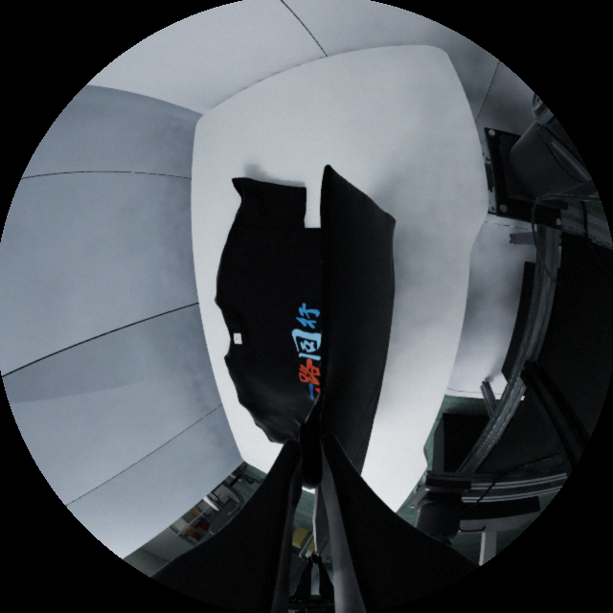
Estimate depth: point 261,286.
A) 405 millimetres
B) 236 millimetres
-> A) 405 millimetres
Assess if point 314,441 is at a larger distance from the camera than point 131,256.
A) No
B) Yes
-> A) No
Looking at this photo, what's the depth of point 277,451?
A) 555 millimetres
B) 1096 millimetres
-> A) 555 millimetres
